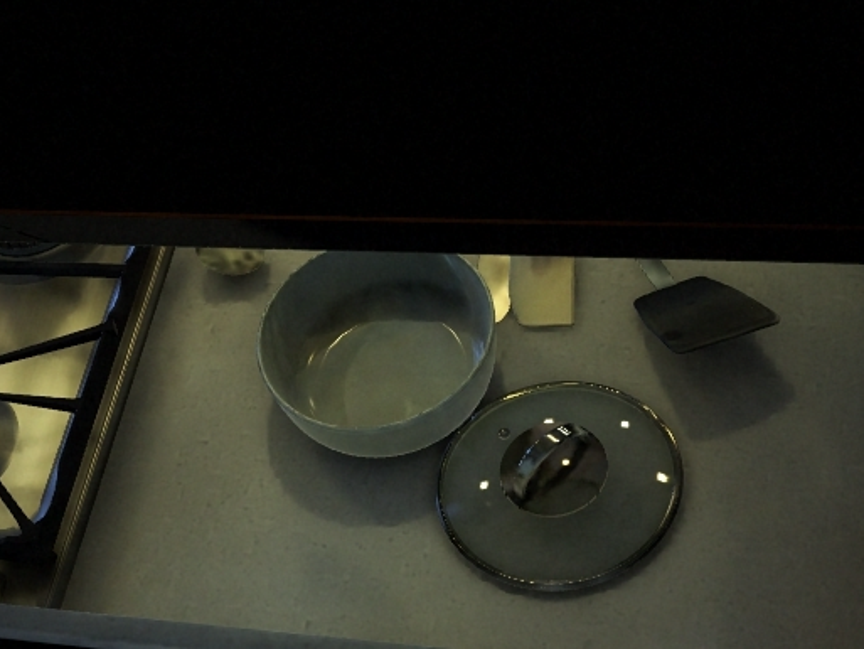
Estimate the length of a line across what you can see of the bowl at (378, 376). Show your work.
Real size ≈ 18.0 cm
Edge pixels: (256, 354), (495, 354)
Size in the image = 495 − 256 = 239 px
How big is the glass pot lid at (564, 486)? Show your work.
Real size ≈ 17.5 cm
Edge pixels: (436, 486), (683, 486)
Size in the image = 683 − 436 = 247 px
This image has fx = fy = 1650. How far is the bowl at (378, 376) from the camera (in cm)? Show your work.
Distance from the camera = focal length × real size ÷ size in the image = 1650 × 18.0 ÷ 239 = 124.3 cm
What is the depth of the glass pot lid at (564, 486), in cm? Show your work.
Distance from the camera = focal length × real size ÷ size in the image = 1650 × 17.5 ÷ 247 = 116.9 cm
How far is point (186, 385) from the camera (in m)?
1.31
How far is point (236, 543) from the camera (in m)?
1.21
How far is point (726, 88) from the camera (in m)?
0.55
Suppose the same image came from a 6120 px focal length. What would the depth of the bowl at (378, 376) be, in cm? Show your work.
Distance from the camera = focal length × real size ÷ size in the image = 6120 × 18.0 ÷ 239 = 460.9 cm
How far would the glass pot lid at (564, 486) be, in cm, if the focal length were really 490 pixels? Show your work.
Distance from the camera = focal length × real size ÷ size in the image = 490 × 17.5 ÷ 247 = 34.7 cm
